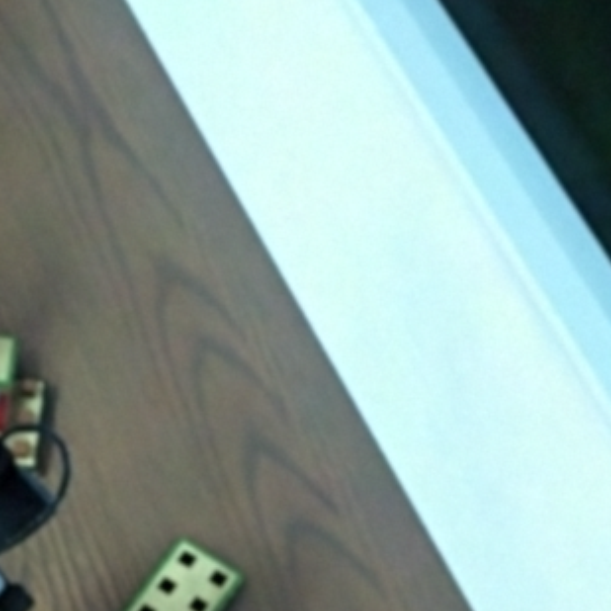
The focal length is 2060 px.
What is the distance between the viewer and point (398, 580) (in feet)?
5.91

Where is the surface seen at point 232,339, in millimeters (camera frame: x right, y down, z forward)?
(-68, 31, 1922)

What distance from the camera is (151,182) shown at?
2.01 m

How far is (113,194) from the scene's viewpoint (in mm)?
1998

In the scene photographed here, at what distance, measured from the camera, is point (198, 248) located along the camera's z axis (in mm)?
1977

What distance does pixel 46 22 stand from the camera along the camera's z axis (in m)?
2.11

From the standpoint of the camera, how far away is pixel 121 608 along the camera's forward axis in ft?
5.71

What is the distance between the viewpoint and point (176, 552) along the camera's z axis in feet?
5.78

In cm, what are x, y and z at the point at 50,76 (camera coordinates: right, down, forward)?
(-25.6, -22.9, 207.1)

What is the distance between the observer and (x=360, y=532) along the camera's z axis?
182.3cm

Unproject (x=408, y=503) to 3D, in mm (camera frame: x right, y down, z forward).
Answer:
(93, 178, 1849)

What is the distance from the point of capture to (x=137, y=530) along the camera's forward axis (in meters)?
1.79
